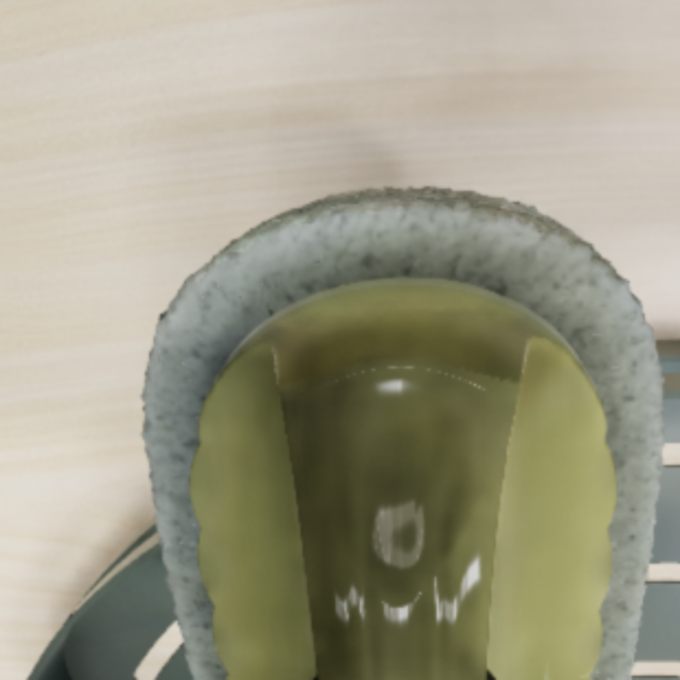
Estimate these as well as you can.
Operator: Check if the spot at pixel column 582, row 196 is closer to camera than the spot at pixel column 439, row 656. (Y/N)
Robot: N.
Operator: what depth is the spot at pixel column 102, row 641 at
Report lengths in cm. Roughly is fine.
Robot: 24
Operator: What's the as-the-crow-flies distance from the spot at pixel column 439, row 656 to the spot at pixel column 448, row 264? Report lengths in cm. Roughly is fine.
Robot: 5
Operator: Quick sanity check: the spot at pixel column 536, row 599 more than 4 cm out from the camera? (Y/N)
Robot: Y.
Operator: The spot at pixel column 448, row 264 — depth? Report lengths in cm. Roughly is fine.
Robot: 10
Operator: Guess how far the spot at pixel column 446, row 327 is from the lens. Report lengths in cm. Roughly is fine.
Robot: 9
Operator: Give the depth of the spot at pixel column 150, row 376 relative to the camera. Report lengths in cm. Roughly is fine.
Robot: 11
